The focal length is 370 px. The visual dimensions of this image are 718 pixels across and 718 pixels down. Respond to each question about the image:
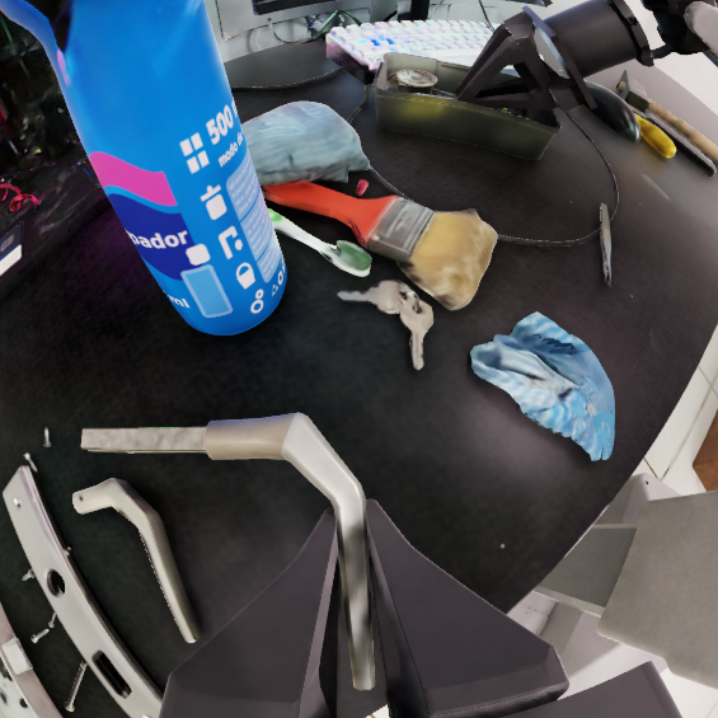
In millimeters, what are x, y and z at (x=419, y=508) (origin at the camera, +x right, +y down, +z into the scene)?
(29, 71, 165)

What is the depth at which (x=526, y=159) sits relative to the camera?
0.273m

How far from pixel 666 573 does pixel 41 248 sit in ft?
2.036

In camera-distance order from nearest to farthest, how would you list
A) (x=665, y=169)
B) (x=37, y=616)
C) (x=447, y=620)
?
(x=447, y=620), (x=37, y=616), (x=665, y=169)

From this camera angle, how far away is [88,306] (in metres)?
0.208

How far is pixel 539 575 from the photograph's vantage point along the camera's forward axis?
15.0 centimetres

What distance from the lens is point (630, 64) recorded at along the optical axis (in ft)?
1.686

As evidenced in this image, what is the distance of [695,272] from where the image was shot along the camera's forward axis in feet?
0.777

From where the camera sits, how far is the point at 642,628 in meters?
0.201

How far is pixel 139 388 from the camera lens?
186 millimetres

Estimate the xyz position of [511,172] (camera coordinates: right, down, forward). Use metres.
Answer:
(0.124, -0.157, 0.263)

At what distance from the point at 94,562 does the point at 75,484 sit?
46mm

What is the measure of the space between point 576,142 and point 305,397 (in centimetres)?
37.1

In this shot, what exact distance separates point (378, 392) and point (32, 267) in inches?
11.89

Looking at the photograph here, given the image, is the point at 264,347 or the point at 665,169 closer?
the point at 264,347

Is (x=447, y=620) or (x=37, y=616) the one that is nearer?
(x=447, y=620)

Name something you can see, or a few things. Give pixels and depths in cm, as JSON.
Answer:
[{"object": "metal lock plate", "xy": [76, 618], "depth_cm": 12.5}, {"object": "dark plastic tool tub", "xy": [440, 116], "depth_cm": 25.3}, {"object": "blue cleaner bottle", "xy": [151, 109], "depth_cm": 8.0}, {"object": "grey blue cloth", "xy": [320, 134], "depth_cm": 22.0}, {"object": "keys", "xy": [409, 310], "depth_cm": 20.0}, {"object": "silver door handle", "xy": [268, 433], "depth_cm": 10.4}]

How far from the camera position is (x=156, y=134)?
0.087m
